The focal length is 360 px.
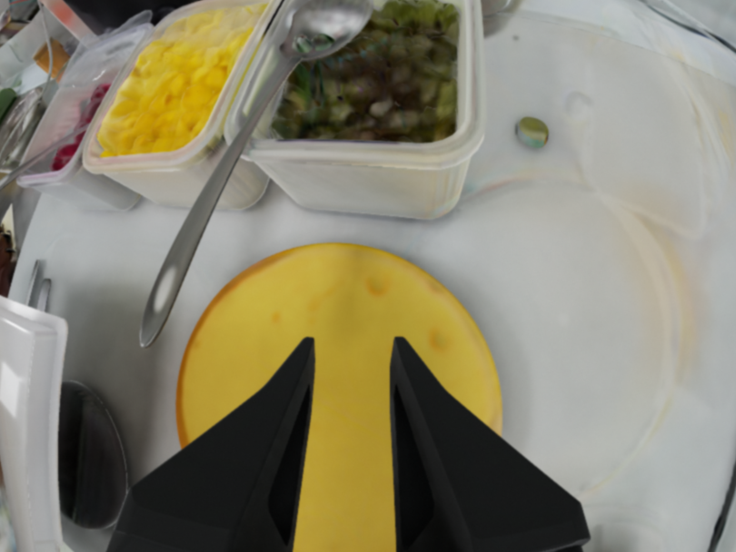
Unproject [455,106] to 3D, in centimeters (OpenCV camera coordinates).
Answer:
(6.2, -11.6, 22.4)

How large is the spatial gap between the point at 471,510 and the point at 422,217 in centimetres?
23.5

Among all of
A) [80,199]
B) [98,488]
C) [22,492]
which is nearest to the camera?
[22,492]

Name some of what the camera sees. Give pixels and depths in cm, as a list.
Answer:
- red fruit tub [92, 70]: 26.1 cm
- green fruit tub [428, 176]: 19.5 cm
- white cake stand [18, 342]: 13.4 cm
- steel serving spoon [353, 6]: 23.5 cm

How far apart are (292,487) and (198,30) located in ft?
1.206

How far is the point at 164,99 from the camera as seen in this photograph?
9.61 inches

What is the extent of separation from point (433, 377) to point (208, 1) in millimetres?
385

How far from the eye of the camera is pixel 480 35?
0.615 feet

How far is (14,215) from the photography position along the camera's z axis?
16.23 inches

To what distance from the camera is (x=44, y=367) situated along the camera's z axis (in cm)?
13.6

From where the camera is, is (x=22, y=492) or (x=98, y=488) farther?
(x=98, y=488)

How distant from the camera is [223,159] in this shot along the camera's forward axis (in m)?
0.183

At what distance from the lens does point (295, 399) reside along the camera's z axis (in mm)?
79

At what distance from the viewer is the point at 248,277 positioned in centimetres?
25.1

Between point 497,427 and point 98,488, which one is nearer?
point 497,427

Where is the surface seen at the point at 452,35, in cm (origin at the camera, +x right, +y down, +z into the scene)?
(7.4, -20.2, 25.2)

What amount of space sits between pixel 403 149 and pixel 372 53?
0.142m

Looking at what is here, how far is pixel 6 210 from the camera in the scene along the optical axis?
16.79 inches
